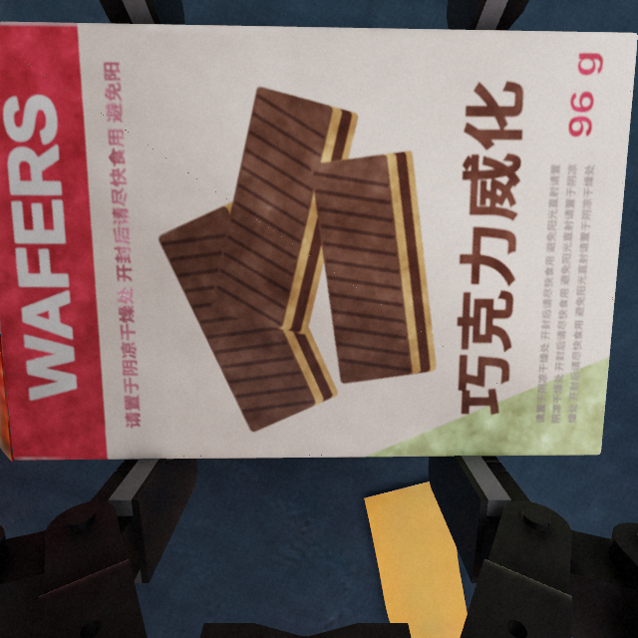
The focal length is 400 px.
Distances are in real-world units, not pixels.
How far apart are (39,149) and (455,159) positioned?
9.6cm

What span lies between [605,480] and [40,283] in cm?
25.9

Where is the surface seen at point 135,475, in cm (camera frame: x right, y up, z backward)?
(-4.4, -3.7, -9.4)

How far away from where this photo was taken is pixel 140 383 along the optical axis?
98 mm

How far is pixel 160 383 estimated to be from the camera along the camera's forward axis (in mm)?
98

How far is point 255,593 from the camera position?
0.691ft

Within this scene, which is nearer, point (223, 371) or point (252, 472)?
point (223, 371)

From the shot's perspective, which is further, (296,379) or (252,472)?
(252,472)

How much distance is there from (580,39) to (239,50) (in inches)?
3.06

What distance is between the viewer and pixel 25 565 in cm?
7.4

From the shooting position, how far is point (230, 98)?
9.1cm

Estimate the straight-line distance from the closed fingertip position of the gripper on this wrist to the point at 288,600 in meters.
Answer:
0.140

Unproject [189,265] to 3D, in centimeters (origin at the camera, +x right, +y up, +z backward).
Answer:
(-3.1, 1.3, -9.5)

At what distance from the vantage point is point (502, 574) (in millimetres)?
60

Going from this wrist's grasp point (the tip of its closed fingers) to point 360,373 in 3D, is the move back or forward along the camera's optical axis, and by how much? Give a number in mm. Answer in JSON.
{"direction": "back", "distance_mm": 27}

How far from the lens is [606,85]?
92 millimetres

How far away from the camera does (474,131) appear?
92 millimetres

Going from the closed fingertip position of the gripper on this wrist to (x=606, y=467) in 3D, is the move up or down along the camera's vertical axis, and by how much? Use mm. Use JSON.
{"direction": "down", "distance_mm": 36}

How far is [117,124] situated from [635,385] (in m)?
0.243

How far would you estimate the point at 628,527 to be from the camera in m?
0.076

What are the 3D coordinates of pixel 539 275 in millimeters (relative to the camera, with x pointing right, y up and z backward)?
(54, 11, -96)

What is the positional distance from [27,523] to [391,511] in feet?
0.607

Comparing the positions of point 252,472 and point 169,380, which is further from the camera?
point 252,472

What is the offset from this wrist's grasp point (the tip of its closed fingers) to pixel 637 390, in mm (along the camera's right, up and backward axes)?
(161, 5, -72)

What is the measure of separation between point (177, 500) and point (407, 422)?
0.066m
